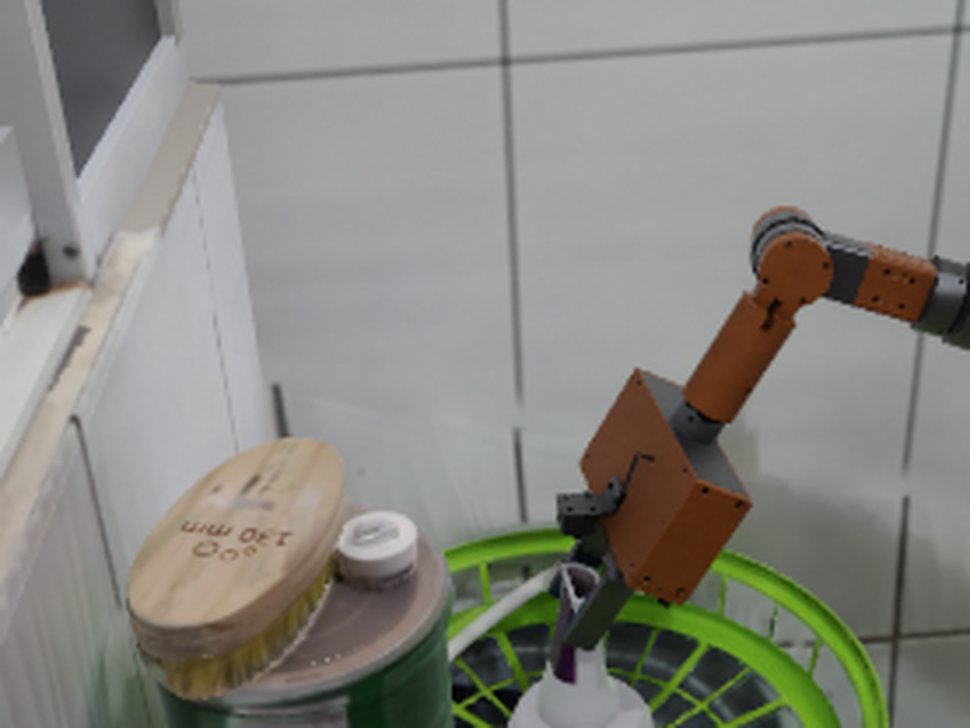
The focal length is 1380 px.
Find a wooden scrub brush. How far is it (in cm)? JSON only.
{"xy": [281, 537], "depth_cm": 53.9}
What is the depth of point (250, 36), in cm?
100.8
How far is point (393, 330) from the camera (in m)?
1.131
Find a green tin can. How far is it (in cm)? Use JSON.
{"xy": [369, 649], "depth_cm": 54.4}
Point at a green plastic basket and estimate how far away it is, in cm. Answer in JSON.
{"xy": [786, 593], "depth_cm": 113.1}
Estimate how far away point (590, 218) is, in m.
1.093
